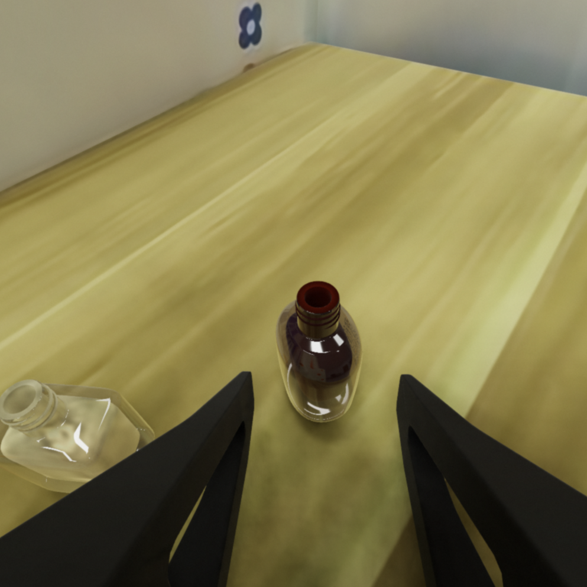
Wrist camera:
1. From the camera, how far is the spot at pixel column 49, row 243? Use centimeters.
about 20.8 centimeters
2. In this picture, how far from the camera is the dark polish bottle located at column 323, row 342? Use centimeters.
about 11.1 centimeters
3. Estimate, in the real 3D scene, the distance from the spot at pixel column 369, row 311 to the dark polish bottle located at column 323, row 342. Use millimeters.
about 62 millimeters
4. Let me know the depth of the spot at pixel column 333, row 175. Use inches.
about 9.3 inches
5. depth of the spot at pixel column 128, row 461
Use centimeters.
about 6.5 centimeters
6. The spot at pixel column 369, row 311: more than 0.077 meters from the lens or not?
yes
